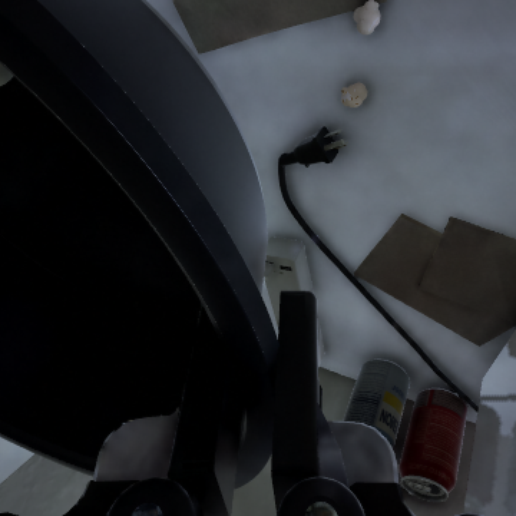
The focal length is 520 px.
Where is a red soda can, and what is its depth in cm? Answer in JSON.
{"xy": [427, 442], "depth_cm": 59.5}
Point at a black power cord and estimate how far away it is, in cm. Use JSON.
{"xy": [314, 149], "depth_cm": 44.3}
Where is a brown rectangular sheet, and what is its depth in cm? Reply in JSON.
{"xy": [392, 271], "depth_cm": 53.9}
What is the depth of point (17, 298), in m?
0.195
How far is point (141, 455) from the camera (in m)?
0.080
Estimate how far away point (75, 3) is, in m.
0.084
